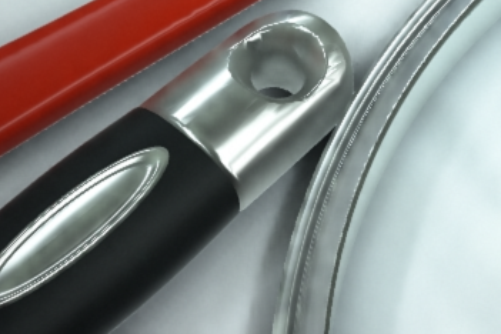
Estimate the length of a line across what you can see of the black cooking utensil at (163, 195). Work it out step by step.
Actual size ≈ 2.6 cm
Edges: (106, 127), (206, 246)
Apparent size = √((206 - 106)² + (246 - 127)²) = 155 px
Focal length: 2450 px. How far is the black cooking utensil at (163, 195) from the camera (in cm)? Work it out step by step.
Distance = focal length · actual size / apparent size = 2450 · 2.6 / 155 = 41.1 cm
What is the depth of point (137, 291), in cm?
39.4
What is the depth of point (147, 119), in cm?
40.8
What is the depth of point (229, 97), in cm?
41.1
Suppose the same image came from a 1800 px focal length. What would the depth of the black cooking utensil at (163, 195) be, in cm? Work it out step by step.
Distance = focal length · actual size / apparent size = 1800 · 2.6 / 155 = 30.2 cm
